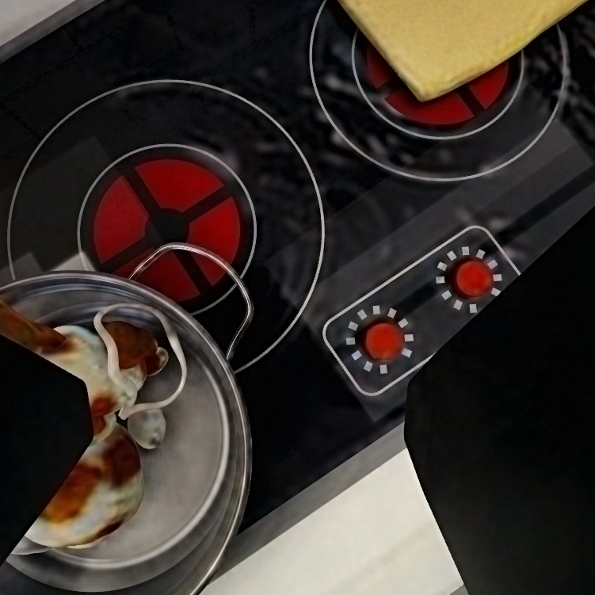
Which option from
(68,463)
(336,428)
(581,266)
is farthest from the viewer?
(336,428)

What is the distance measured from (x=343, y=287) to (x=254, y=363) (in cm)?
3.9

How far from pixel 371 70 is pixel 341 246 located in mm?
65

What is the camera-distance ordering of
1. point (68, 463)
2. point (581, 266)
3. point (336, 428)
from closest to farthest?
point (581, 266), point (68, 463), point (336, 428)

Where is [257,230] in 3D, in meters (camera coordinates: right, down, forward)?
(-0.014, -0.023, 0.161)

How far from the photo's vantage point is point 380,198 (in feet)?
0.533

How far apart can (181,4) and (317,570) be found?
201 mm

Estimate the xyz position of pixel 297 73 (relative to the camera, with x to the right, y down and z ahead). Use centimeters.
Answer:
(0.0, -8.0, 16.8)

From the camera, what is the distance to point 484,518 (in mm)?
52

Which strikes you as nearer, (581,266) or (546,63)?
(581,266)

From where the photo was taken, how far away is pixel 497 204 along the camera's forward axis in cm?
16.2

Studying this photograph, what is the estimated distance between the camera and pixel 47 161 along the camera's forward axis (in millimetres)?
163

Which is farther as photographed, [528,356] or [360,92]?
[360,92]

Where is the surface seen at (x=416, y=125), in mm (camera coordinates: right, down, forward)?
(42, -60, 166)

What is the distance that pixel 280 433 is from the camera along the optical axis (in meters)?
0.153

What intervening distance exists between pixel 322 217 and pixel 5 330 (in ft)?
0.326

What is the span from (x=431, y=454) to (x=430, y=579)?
0.362 ft

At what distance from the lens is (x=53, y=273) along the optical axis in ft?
0.419

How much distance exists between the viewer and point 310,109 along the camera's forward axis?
0.166 metres

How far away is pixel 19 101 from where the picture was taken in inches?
6.53

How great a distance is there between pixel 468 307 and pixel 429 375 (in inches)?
3.83

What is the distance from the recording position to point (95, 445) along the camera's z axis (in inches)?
4.97

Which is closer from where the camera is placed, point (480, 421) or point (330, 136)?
point (480, 421)
